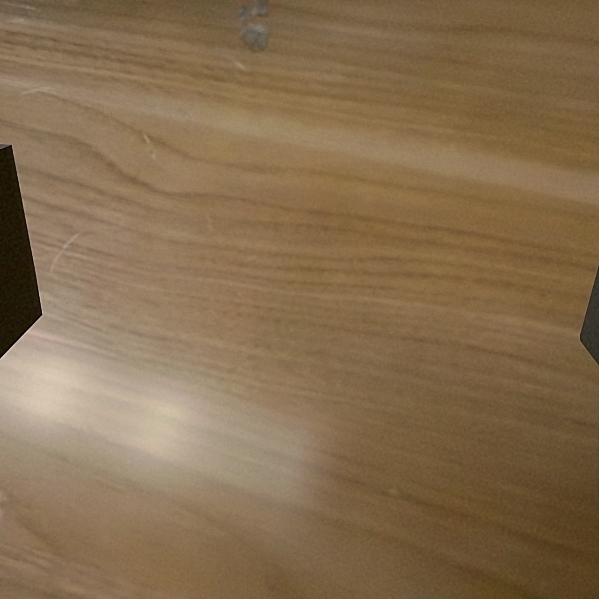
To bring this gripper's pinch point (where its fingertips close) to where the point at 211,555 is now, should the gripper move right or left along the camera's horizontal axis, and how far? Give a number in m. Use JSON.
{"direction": "left", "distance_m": 0.035}

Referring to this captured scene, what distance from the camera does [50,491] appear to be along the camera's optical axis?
23.2 cm

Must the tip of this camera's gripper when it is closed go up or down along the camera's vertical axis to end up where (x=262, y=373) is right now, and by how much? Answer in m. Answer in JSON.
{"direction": "down", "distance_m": 0.038}

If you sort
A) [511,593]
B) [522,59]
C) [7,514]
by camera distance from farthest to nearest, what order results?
[522,59] > [7,514] > [511,593]

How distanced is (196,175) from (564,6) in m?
0.175

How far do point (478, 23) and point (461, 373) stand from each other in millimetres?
152

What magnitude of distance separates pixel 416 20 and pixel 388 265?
4.41 inches

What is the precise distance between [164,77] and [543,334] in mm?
195

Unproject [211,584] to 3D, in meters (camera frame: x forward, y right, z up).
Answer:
(0.220, -0.033, -0.106)

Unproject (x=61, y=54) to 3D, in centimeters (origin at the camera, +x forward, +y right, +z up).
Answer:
(27.3, -11.0, 11.3)

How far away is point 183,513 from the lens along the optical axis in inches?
8.92

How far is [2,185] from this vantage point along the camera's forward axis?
8.5 centimetres

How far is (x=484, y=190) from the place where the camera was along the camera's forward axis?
242 millimetres

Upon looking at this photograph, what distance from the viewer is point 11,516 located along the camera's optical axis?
0.760 ft

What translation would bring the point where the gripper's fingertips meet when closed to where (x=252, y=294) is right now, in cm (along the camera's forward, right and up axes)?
(15.0, -2.1, -0.6)

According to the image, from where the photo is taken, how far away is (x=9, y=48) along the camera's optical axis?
276 millimetres

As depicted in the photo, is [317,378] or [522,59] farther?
[522,59]

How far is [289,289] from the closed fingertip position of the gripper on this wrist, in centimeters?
14.9

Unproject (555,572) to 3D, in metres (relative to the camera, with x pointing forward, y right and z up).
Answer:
(0.211, 0.091, -0.097)

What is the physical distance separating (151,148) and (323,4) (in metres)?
0.101

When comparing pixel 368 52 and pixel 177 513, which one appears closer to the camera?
pixel 177 513

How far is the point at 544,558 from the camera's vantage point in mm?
212

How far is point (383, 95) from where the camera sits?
0.255 meters

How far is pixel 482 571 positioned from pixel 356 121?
183 mm

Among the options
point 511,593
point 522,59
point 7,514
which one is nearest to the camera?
point 511,593

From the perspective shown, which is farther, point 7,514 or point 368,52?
point 368,52

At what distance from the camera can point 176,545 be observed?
0.224 meters
